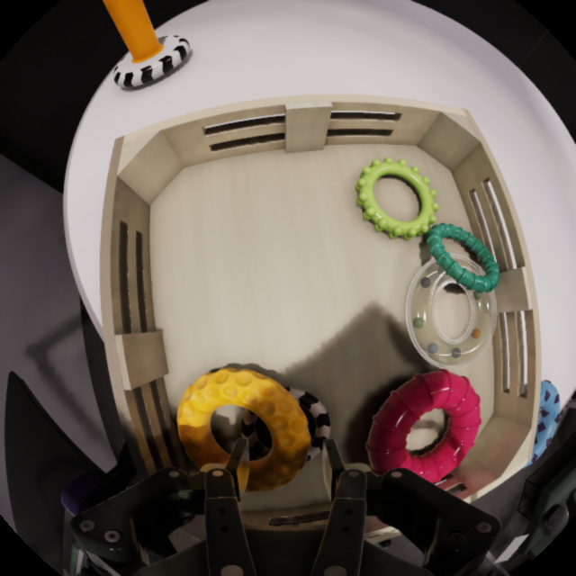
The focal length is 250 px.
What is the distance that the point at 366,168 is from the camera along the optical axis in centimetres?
16.3

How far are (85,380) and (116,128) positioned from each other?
158.6 cm

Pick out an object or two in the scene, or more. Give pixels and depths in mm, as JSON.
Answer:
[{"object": "lime green ring", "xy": [407, 231], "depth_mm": 161}, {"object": "clear ring", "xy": [481, 327], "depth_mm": 145}, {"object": "yellow-orange ring", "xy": [275, 470], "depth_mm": 120}, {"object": "teal green ring", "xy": [485, 286], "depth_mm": 128}, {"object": "orange post", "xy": [152, 49], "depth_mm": 170}, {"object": "pinkish-red ring", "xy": [461, 423], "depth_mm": 133}]

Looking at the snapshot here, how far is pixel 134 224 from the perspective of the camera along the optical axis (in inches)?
5.81

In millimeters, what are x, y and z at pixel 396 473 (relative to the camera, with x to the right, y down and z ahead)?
(46, 79, 80)

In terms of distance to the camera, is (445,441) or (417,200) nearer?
(445,441)

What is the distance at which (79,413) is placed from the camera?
0.97m

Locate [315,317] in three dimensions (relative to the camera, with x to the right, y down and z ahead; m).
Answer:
(0.018, 0.019, 0.164)

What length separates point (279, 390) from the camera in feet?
0.44

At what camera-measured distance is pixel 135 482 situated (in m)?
1.08

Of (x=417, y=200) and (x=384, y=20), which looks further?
(x=384, y=20)

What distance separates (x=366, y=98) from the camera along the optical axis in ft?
0.44

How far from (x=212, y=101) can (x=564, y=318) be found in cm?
46.3

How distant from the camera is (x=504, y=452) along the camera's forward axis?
0.12m

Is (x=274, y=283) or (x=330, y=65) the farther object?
(x=330, y=65)

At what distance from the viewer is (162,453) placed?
4.89 inches

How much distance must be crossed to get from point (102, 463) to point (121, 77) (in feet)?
5.88

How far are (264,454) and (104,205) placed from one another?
19.0cm
